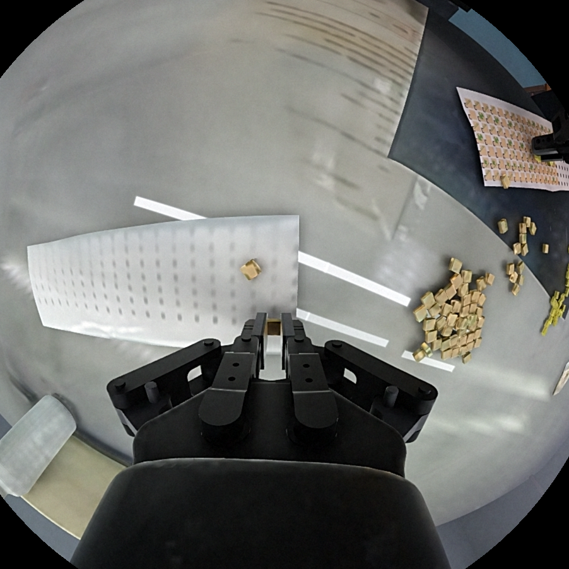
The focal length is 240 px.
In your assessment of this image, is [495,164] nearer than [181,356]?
No

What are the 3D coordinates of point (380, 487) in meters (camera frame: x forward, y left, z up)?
(0.023, -0.014, -0.029)

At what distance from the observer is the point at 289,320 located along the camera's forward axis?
14.2 centimetres

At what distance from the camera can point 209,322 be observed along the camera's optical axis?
0.564ft

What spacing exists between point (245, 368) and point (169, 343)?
127 mm

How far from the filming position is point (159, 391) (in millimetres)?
78

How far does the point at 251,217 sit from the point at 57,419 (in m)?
0.379

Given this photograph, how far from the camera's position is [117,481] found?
23 mm

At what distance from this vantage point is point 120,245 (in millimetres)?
153

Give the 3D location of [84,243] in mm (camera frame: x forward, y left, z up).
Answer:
(151, 173, 37)

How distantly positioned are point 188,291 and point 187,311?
1.6 cm

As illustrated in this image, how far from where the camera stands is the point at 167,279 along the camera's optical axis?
162mm

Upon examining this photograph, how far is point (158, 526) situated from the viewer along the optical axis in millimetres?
14

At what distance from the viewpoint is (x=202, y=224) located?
0.153 metres

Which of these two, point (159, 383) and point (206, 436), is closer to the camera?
point (206, 436)

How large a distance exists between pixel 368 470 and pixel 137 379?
85 millimetres

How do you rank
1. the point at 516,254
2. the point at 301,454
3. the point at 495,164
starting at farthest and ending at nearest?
the point at 516,254, the point at 495,164, the point at 301,454
